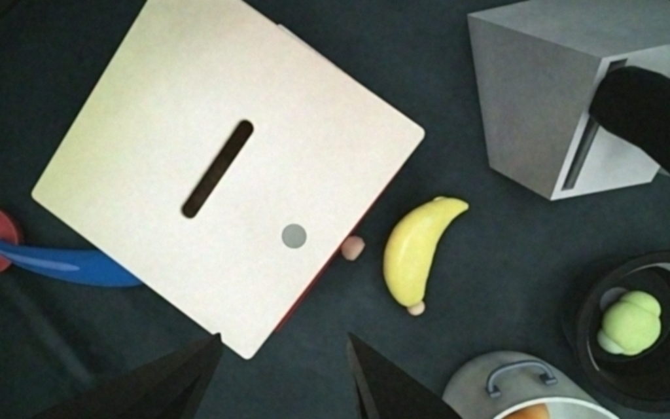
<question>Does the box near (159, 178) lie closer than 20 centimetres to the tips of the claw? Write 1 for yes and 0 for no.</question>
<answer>1</answer>
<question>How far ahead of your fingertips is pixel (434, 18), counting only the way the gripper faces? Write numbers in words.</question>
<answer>sixteen centimetres</answer>
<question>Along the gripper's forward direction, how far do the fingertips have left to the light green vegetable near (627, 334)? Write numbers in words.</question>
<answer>seven centimetres</answer>
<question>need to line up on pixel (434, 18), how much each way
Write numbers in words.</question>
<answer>right by nine centimetres, up by fourteen centimetres</answer>
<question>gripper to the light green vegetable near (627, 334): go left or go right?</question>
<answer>right</answer>
